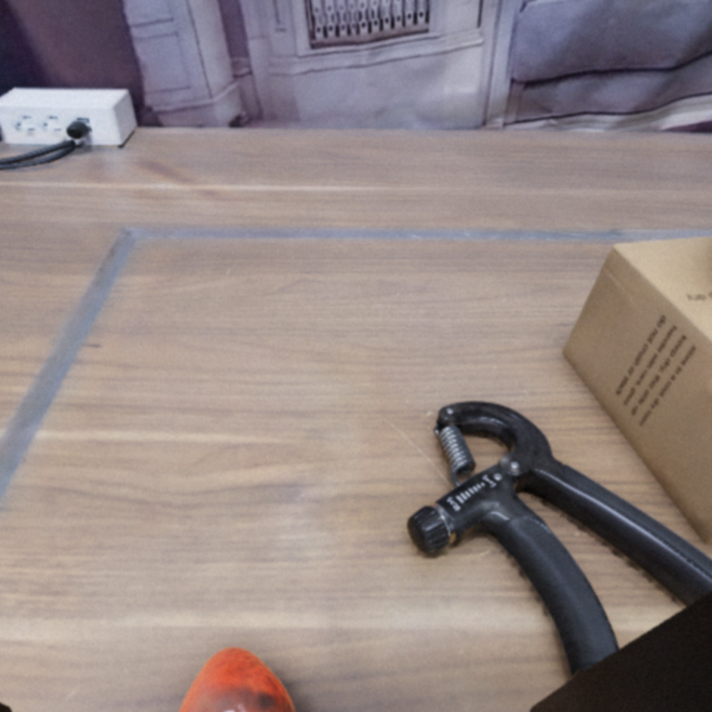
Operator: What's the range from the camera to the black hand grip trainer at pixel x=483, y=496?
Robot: 25.4 cm.
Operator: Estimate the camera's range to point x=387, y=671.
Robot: 20.8 cm.
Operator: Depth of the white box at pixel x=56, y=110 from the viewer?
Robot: 58.9 cm.
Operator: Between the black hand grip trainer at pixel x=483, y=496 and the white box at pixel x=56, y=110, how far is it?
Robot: 63.2 cm.
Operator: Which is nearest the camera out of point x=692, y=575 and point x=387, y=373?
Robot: Point x=692, y=575.
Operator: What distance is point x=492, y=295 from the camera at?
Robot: 42.6 cm.
